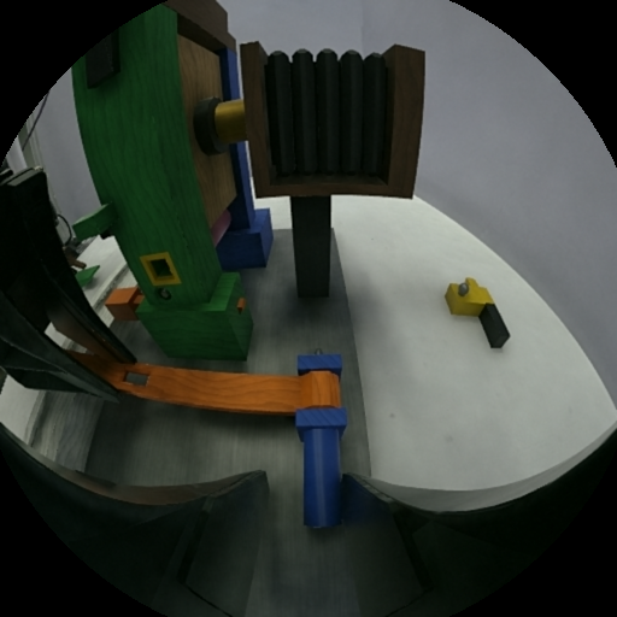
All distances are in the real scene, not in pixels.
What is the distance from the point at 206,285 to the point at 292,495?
10.9 centimetres

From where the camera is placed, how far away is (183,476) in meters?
0.09

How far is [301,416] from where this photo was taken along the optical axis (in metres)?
0.09

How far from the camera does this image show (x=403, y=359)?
14.4 cm

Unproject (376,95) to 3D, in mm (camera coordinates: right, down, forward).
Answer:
(29, -90, 67)

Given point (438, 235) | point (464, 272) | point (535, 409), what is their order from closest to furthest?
point (535, 409)
point (464, 272)
point (438, 235)

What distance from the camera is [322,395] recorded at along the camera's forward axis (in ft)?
0.30

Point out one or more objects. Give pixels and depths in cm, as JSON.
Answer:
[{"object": "green post", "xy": [175, 240], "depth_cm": 8.4}, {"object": "yellow angular block", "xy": [459, 300], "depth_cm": 15.8}, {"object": "orange bar", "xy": [227, 389], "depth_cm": 9.8}]

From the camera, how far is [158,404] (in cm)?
11.5

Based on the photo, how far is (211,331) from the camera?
0.388ft

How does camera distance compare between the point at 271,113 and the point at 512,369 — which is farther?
the point at 512,369

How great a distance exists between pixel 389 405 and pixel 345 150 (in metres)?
0.14

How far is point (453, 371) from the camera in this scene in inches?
5.26

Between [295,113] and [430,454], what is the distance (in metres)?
0.18

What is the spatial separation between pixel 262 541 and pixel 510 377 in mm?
188

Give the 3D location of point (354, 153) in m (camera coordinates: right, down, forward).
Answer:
(0.021, -0.069, 0.087)

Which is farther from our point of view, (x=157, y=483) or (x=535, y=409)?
(x=535, y=409)

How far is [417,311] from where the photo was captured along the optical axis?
174 millimetres
